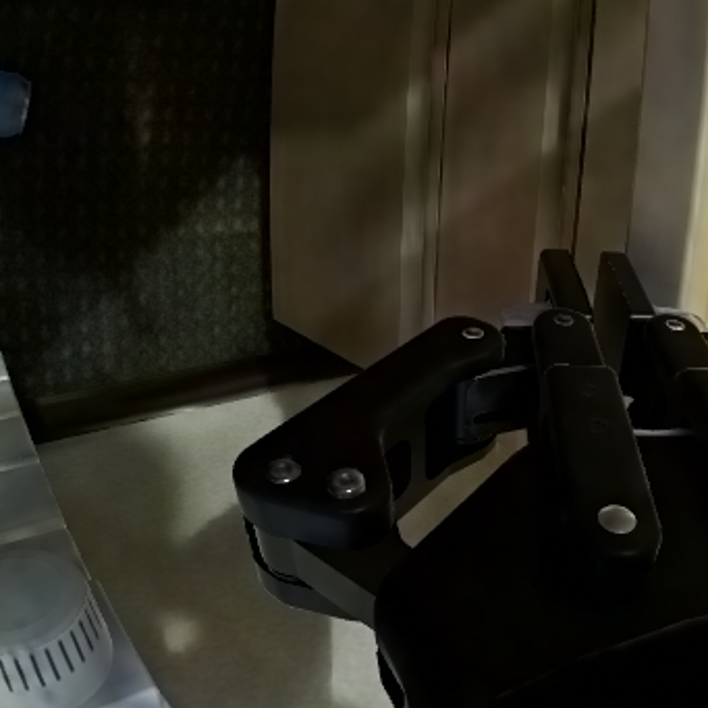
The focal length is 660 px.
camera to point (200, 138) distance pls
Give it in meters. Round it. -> 0.76 m.
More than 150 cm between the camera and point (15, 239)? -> No.
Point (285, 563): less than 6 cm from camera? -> No.
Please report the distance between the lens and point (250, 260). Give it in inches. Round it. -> 34 in.
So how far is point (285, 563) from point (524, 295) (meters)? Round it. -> 0.39 m.
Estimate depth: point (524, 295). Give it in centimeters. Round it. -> 45 cm.
